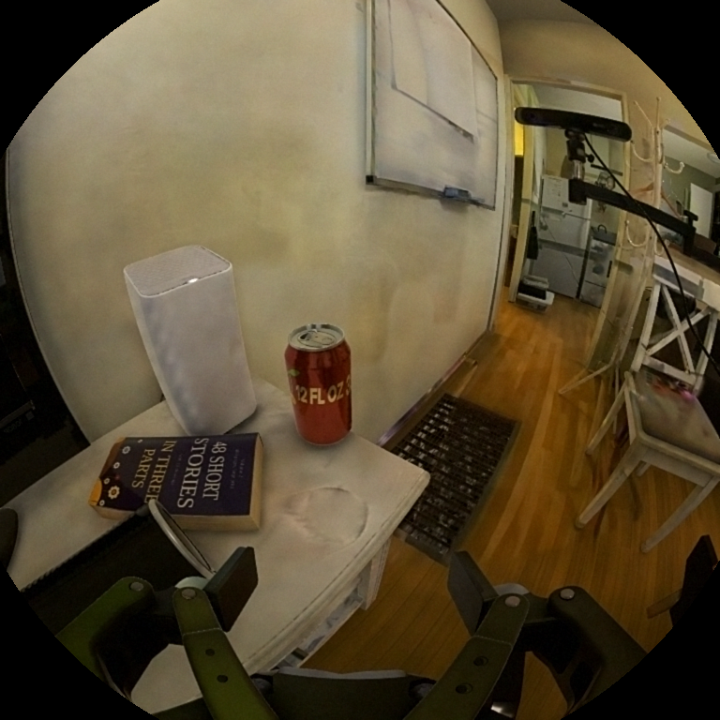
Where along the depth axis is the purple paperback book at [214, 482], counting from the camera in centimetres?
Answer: Estimated at 22.0 centimetres.
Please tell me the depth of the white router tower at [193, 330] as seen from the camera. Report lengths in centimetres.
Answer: I'd say 23.6 centimetres.
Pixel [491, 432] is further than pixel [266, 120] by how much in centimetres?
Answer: Close to 87.5 centimetres.
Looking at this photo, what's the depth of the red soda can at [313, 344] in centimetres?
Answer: 25.6 centimetres from the camera.
